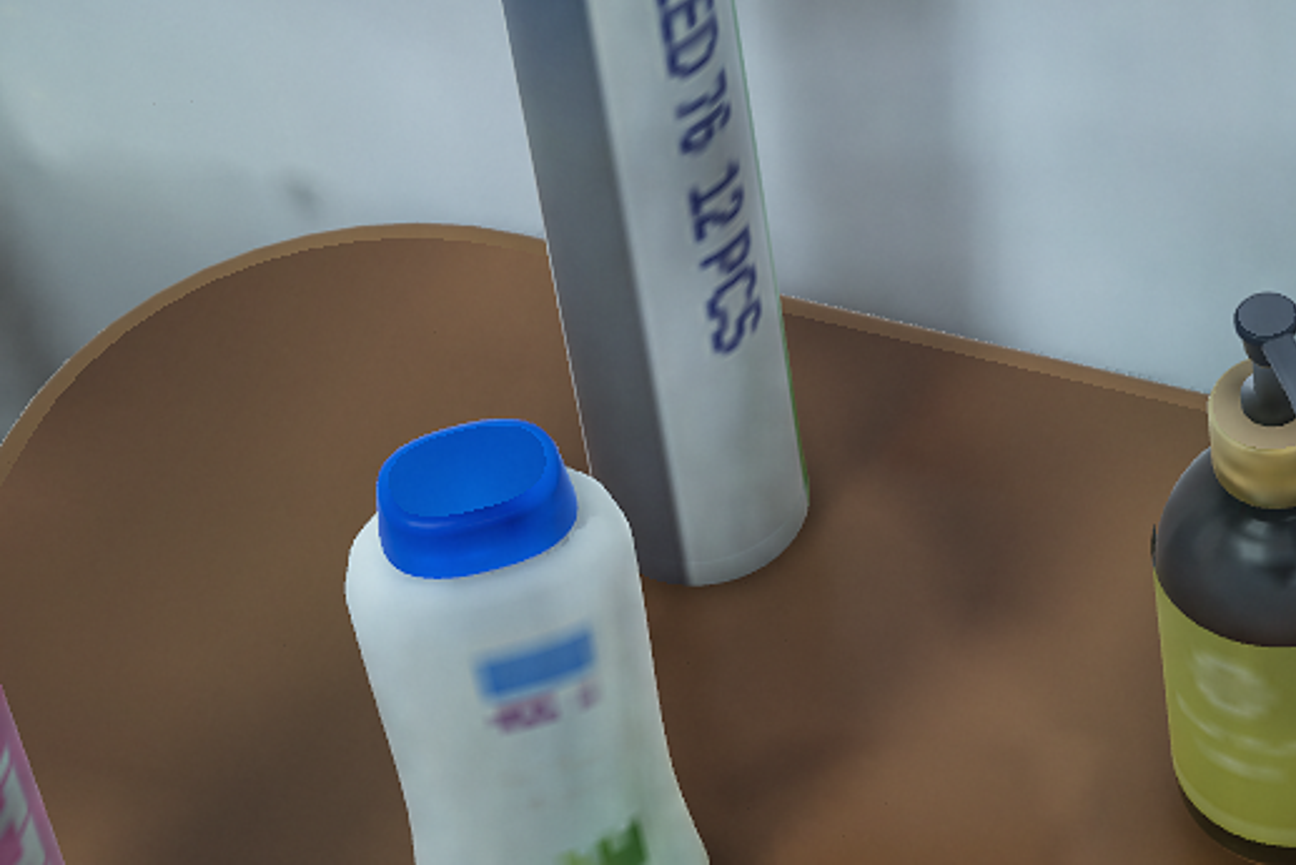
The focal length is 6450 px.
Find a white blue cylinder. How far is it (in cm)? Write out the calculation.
Position in the image: (700, 497)
Opposite edges: (537, 192), (756, 150)
Apparent span = √((756 - 537)² + (192 - 150)²) = 223 px
Real span ≈ 6.5 cm
Depth = focal length × real span / apparent span = 6450 × 6.5 / 223 = 188.0 cm
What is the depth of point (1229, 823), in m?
1.885
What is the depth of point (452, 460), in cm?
175.5
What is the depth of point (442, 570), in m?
1.753
